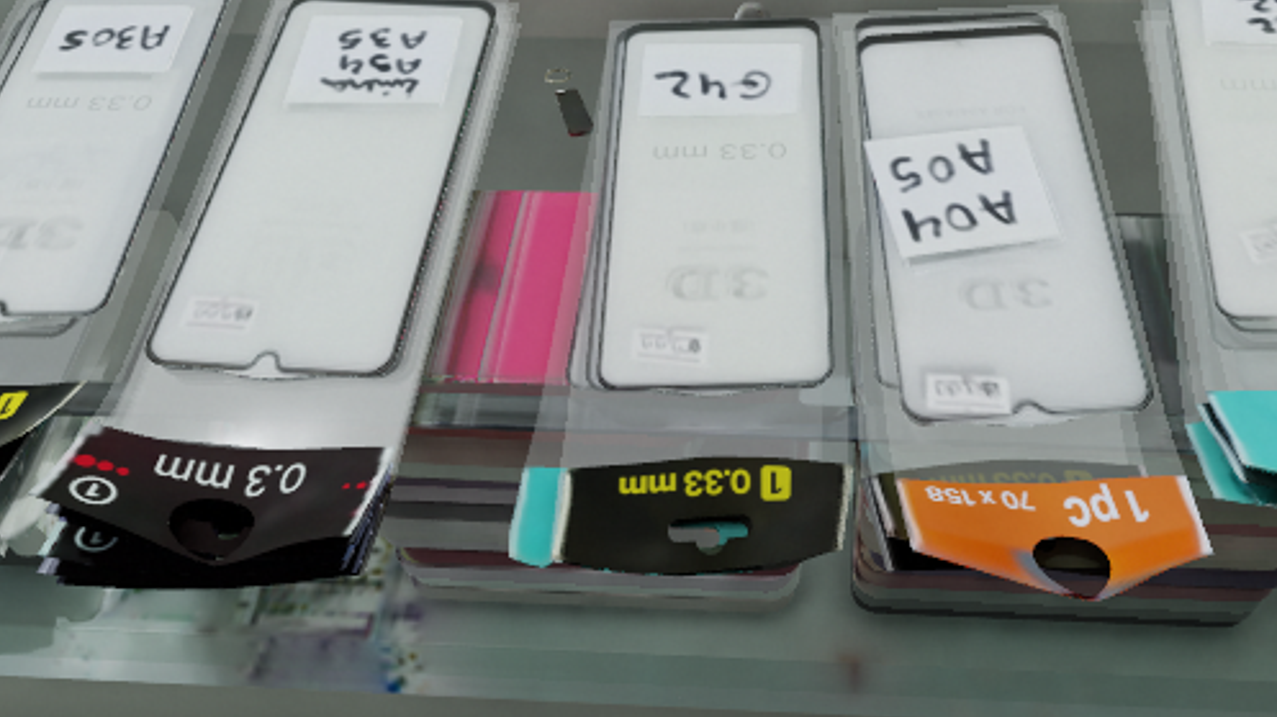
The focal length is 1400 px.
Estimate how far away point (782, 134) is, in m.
0.471
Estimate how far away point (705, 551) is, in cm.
38.2
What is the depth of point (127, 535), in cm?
36.4
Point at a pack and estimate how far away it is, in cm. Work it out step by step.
Location: (995, 104)
Edge pixels: (876, 342), (1130, 272)
Size in the image = √((1130 − 876)² + (342 − 272)²) = 263 px
Actual size ≈ 8.2 cm
Depth = focal length × actual size / size in the image = 1400 × 8.2 / 263 = 43.7 cm
